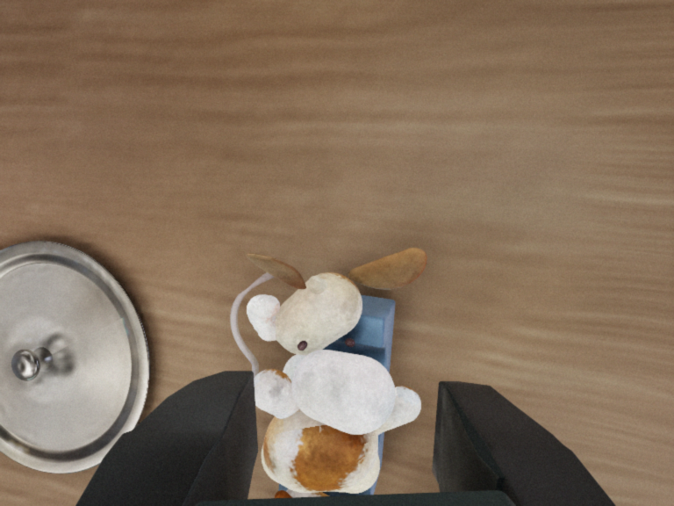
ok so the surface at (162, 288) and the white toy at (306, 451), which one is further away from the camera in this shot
surface at (162, 288)
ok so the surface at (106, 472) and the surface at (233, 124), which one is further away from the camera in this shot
surface at (233, 124)
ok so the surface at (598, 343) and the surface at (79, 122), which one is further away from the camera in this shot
surface at (79, 122)
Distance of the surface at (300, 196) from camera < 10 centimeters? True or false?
false
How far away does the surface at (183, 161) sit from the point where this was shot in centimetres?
19.0
